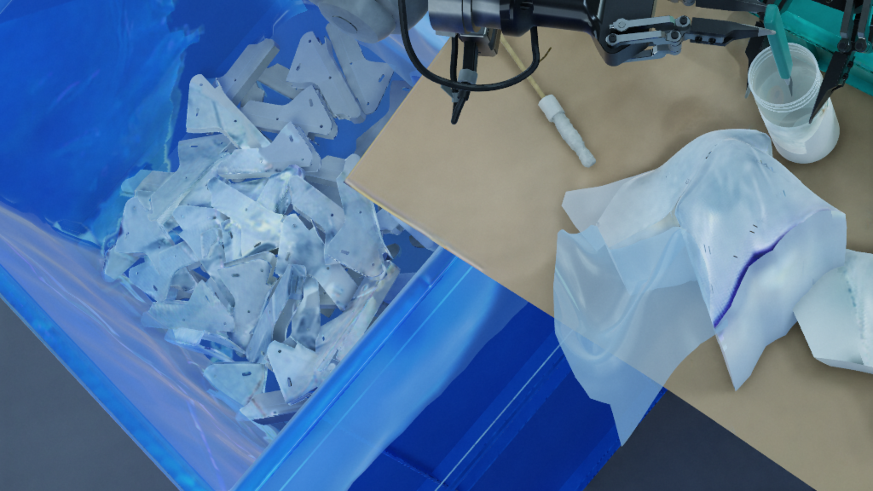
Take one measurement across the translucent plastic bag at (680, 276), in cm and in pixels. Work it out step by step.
Actual span ~ 23.9 cm
Edges: (556, 337), (829, 204)
Span in pixels = sqrt((829 - 556)**2 + (337 - 204)**2) = 304 px
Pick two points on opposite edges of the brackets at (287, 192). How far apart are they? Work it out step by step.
Actual span ~ 43.0 cm
Edges: (172, 328), (393, 70)
Span in pixels = sqrt((393 - 172)**2 + (328 - 70)**2) = 340 px
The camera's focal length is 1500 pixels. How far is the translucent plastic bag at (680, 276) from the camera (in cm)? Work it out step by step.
Distance from the camera = focal length * actual span / span in pixels = 1500 * 23.9 / 304 = 117.9 cm
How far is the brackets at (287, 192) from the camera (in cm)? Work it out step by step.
Distance from the camera = focal length * actual span / span in pixels = 1500 * 43.0 / 340 = 189.7 cm
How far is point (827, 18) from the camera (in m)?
1.320
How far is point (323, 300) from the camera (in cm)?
181.8
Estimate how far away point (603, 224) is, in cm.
130.2
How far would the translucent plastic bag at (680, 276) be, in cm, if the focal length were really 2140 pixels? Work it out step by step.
Distance from the camera = focal length * actual span / span in pixels = 2140 * 23.9 / 304 = 168.2 cm
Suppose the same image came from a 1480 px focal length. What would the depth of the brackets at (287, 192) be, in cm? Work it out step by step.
Distance from the camera = focal length * actual span / span in pixels = 1480 * 43.0 / 340 = 187.2 cm
